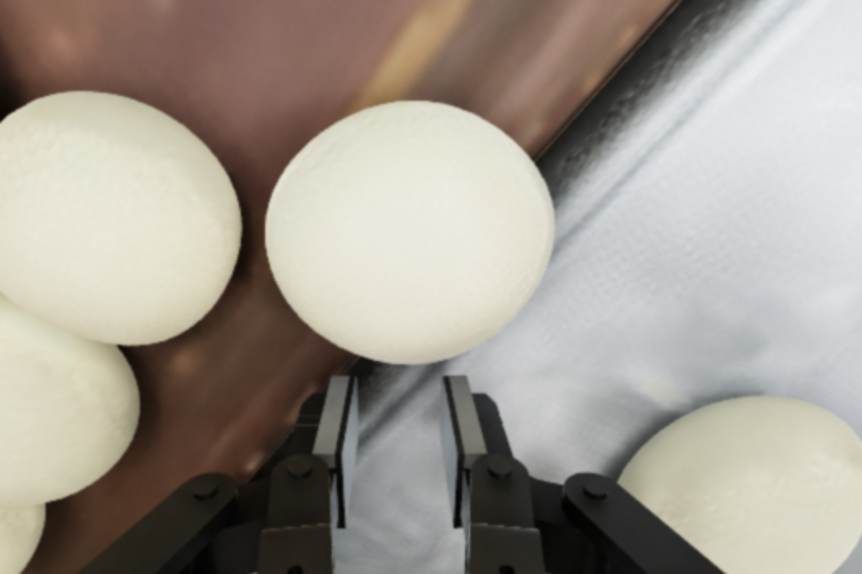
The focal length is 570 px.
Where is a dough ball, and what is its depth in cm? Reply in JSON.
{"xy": [103, 249], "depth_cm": 11.2}
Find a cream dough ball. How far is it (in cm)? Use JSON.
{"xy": [366, 257], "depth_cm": 11.7}
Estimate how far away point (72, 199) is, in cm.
10.9
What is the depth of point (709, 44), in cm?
13.3
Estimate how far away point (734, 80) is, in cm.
13.3
